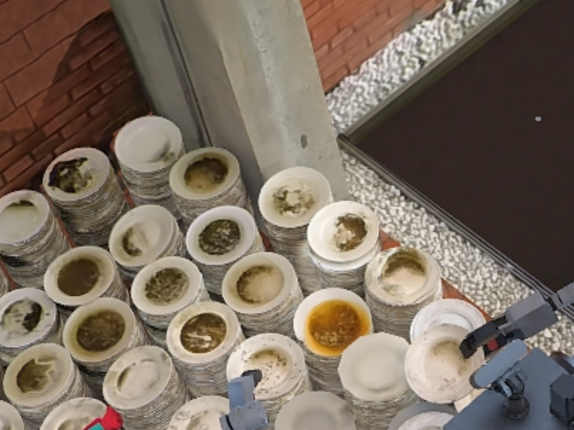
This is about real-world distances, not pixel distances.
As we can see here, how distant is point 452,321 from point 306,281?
2.296 feet

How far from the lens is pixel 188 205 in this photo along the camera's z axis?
15.683ft

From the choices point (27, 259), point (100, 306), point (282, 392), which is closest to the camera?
point (282, 392)

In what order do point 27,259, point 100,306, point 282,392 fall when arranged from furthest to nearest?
point 27,259
point 100,306
point 282,392

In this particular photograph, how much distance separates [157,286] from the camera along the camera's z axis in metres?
4.603

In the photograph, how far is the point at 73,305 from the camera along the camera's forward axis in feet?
15.129

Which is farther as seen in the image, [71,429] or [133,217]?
[133,217]

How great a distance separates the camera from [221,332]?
175.04 inches

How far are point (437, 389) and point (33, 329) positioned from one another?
133.4 cm

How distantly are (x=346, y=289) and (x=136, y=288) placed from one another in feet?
2.189

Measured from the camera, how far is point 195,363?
4.375m

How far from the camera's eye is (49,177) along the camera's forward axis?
4958 mm

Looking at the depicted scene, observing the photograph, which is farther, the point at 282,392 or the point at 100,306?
the point at 100,306

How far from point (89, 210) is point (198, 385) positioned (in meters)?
0.811

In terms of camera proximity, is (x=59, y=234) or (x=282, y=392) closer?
(x=282, y=392)

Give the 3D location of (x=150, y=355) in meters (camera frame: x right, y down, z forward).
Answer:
(-0.417, 0.427, 4.428)

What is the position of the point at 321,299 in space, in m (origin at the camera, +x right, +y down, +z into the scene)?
(0.104, 0.259, 4.431)

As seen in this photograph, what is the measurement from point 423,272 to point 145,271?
2.902 feet

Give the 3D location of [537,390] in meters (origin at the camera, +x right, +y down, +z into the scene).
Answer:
(0.604, 0.424, 3.479)

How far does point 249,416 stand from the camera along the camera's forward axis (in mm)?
3587

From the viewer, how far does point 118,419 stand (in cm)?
427.5

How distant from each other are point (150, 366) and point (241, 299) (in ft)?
1.141

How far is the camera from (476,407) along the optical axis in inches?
137.01
